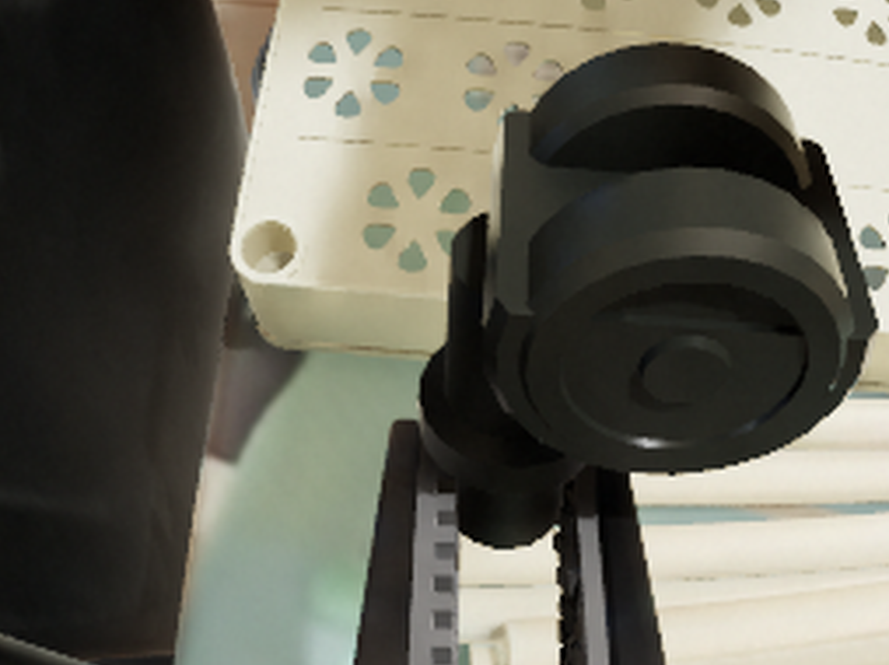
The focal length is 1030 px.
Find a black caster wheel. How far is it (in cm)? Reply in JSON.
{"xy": [568, 330], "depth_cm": 7.7}
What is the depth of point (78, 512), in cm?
36.3
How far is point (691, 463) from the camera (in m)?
0.088
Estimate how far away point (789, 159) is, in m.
0.088
